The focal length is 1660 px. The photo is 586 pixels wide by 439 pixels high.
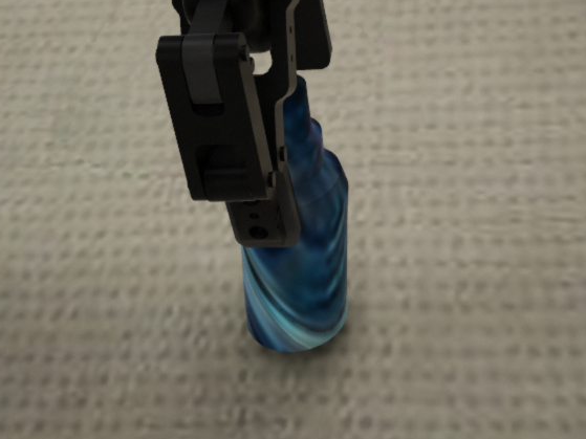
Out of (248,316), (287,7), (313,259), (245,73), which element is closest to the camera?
(245,73)

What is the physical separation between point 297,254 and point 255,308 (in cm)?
4.4

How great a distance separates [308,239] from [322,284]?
1.18 inches

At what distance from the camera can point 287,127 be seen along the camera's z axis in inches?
22.53

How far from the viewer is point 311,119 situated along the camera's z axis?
1.940 feet

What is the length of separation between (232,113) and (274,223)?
0.065 meters

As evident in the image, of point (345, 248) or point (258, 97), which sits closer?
point (258, 97)

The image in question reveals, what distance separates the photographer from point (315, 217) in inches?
23.38

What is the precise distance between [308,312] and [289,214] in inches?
3.66

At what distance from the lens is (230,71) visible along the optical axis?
0.476 metres

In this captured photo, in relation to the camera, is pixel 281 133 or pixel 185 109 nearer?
pixel 185 109

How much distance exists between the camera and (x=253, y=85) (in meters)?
0.491

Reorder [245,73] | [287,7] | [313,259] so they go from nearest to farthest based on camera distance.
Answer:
[245,73] → [287,7] → [313,259]

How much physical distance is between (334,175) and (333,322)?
0.244ft

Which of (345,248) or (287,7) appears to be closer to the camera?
(287,7)

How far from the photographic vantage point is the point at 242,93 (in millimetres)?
481

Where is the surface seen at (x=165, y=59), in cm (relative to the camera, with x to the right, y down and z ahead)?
(-3.7, -4.6, 47.8)

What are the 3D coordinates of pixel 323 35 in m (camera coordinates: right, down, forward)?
(0.011, -0.067, 0.607)

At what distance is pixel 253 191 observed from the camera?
505 mm

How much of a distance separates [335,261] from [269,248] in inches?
1.19

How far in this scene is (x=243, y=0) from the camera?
0.494 meters

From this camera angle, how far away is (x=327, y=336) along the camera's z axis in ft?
2.131

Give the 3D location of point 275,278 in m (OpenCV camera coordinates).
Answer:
(-0.007, 0.022, 0.617)
